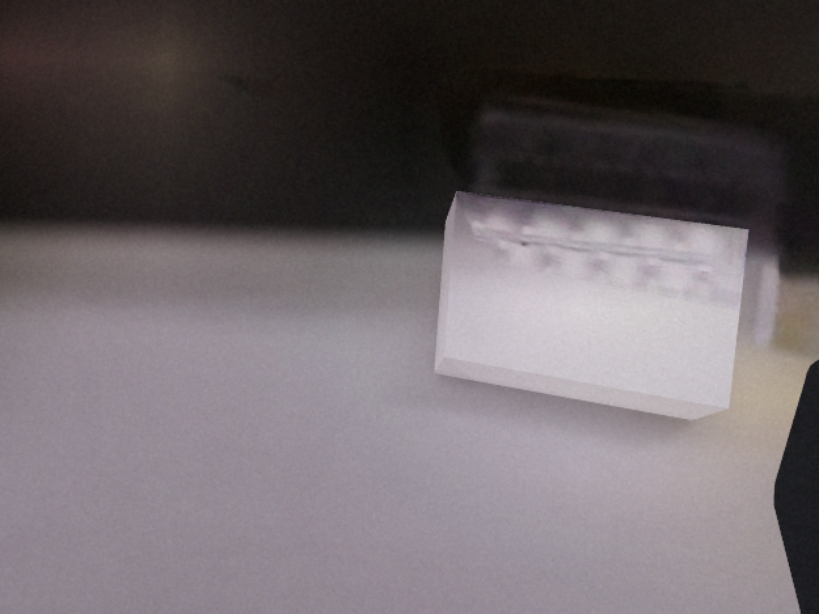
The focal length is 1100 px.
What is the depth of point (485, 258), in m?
0.952
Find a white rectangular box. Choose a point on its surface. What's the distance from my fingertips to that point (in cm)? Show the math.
Where the fingertips would meet: pixel (144, 427), depth ≈ 8.5 cm
White rectangular box: pixel (569, 271), depth ≈ 95.0 cm
Forward = object depth − fingertip depth = 95.0 − 8.5 = 86.5 cm
Right of the fingertips ≈ 21.6 cm
Down from the fingertips ≈ -4.6 cm
Total distance = √(forward² + right² + down²) = √(86.5² + 21.6² + (-4.6)²) = 89.3 cm
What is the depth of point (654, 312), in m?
0.943
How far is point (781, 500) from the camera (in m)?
0.086
